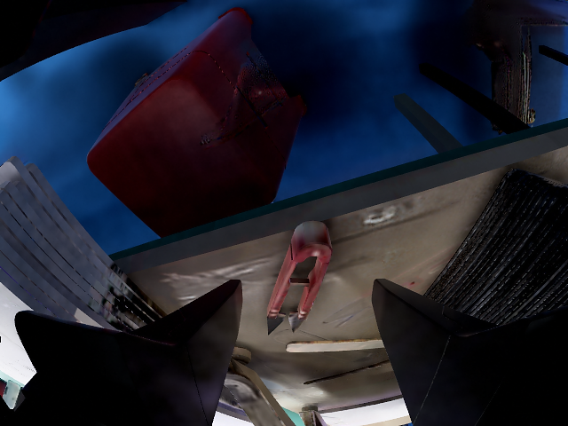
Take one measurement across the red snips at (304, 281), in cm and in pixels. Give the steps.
Real size ≈ 2.1 cm
Endpoints: (279, 273), (320, 287)
Size in pixels = √((320 - 279)² + (287 - 273)²) = 43 px
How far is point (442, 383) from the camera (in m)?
0.056
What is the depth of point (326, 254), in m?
0.116
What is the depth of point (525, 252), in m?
0.099
